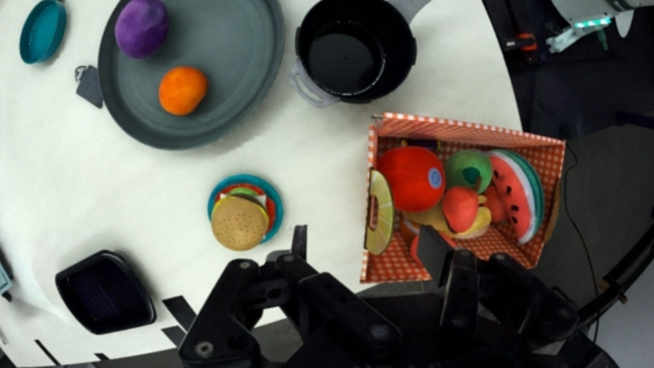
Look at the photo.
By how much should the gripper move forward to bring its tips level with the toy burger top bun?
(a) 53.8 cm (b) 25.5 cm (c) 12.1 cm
c
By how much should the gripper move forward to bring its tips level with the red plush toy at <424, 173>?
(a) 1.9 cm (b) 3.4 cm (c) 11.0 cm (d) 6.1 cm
c
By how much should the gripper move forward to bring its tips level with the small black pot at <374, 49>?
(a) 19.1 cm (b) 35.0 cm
a
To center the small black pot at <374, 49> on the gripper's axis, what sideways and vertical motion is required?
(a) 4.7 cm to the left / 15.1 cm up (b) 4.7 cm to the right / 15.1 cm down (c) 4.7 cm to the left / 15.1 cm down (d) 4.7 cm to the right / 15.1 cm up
d
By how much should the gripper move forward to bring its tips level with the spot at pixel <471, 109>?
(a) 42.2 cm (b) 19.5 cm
b
